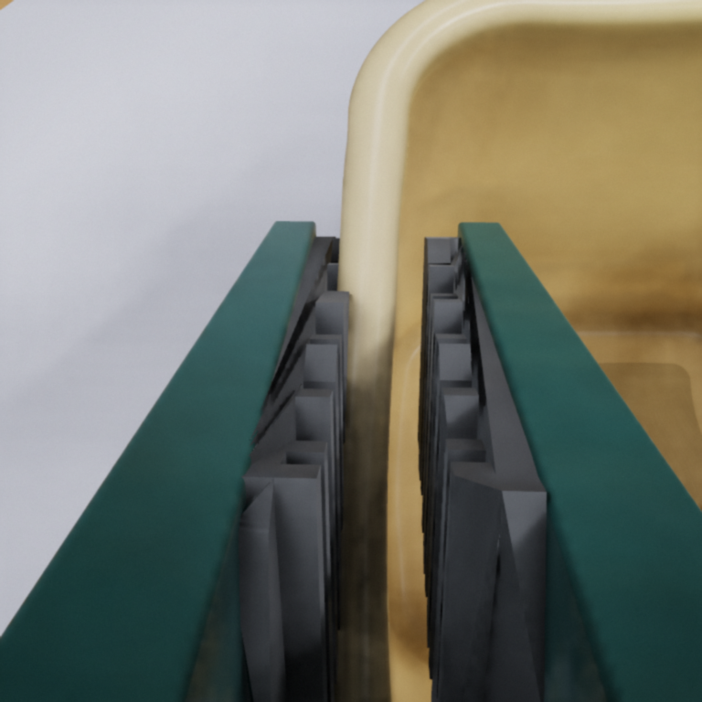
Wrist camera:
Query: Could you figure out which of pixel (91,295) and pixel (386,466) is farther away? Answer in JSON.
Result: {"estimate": "pixel (91,295)"}
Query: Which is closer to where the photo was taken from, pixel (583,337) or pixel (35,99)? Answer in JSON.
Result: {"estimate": "pixel (583,337)"}
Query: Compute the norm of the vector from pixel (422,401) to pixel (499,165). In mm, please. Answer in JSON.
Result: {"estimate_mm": 39}
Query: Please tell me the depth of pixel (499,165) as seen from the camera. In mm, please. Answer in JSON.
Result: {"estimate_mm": 98}
